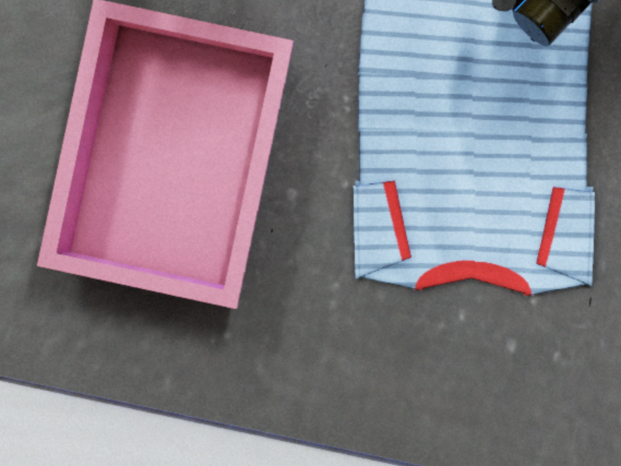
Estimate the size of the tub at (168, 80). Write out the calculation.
Physical size ≈ 36.9 cm
Edge pixels: (136, 288), (193, 19)
Size in the image = √((193 - 136)² + (288 - 19)²) = 275 px
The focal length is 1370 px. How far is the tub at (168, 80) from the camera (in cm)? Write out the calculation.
Depth = focal length · physical size / size in the image = 1370 · 36.9 / 275 = 183.8 cm
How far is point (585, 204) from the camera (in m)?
1.90
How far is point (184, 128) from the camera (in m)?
1.92
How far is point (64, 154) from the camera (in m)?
1.85
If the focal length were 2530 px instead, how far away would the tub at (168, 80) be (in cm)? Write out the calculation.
Depth = focal length · physical size / size in the image = 2530 · 36.9 / 275 = 339.5 cm
